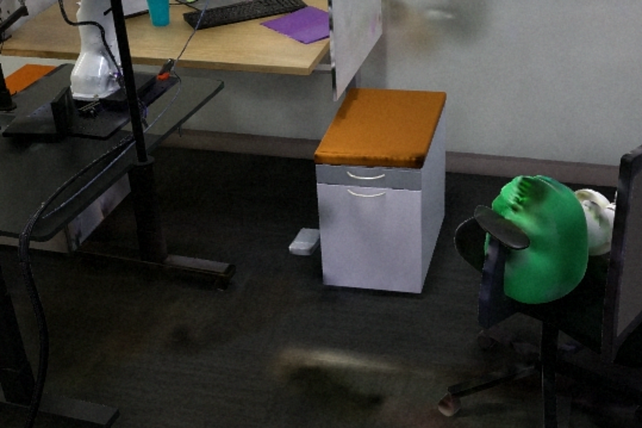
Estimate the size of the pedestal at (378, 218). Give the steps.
True size ≈ 73.5 cm
Opposite edges: (376, 289), (382, 89)
Apparent size = √((382 - 376)² + (289 - 89)²) = 200 px
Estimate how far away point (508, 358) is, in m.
3.254
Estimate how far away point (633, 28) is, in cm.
383.1
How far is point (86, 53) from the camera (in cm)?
307.5
